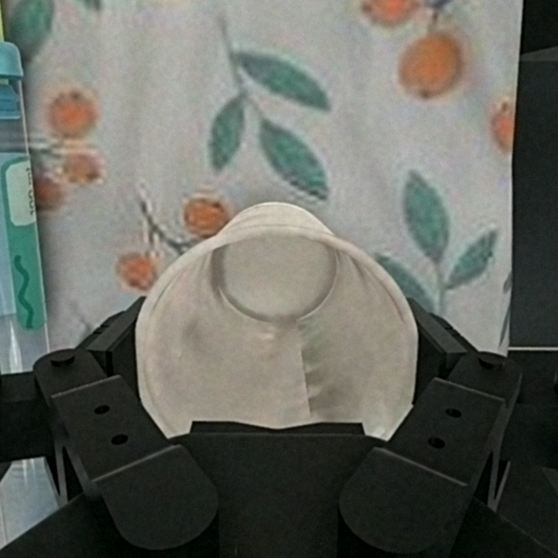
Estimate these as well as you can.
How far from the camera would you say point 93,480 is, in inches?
2.6 inches.
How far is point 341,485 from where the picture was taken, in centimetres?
7.6 centimetres.
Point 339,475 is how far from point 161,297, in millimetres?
69 millimetres.
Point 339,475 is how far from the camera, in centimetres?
7.7 centimetres.
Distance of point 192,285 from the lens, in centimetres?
17.2 centimetres.
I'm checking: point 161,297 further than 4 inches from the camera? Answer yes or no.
Yes.
